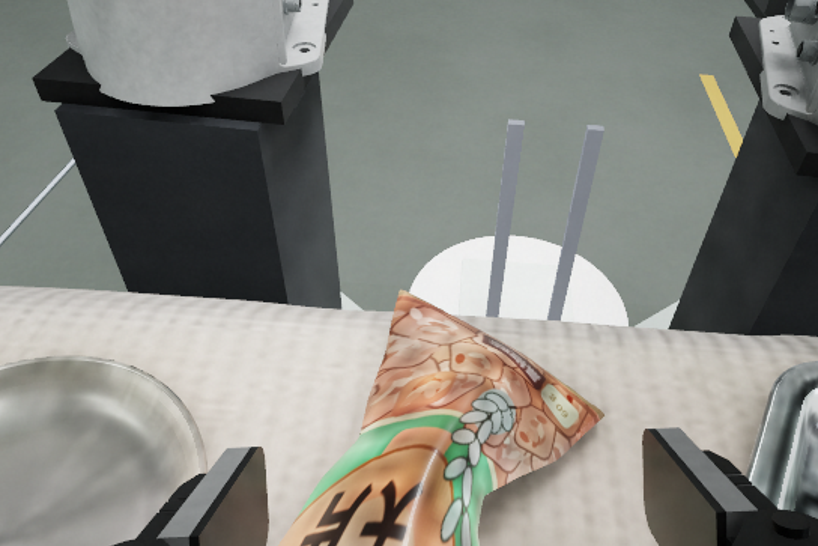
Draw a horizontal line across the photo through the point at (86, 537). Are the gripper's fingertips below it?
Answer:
No.
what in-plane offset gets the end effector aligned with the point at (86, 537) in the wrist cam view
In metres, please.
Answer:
0.13m left and 0.06m down.
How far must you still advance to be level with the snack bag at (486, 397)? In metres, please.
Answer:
Around 0.09m forward.
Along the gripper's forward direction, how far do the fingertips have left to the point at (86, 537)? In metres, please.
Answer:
About 0.08m, forward only.
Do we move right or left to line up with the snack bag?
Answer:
For the snack bag, it's right.
